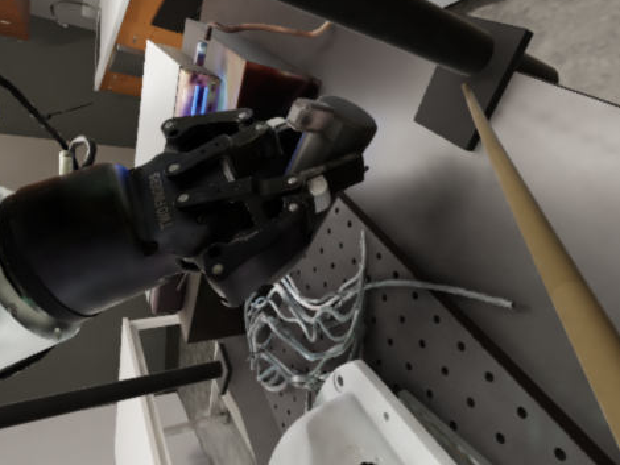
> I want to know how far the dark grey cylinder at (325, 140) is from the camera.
around 21.3 centimeters
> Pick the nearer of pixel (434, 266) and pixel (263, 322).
pixel (434, 266)
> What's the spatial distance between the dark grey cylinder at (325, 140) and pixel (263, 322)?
around 31.0 centimeters
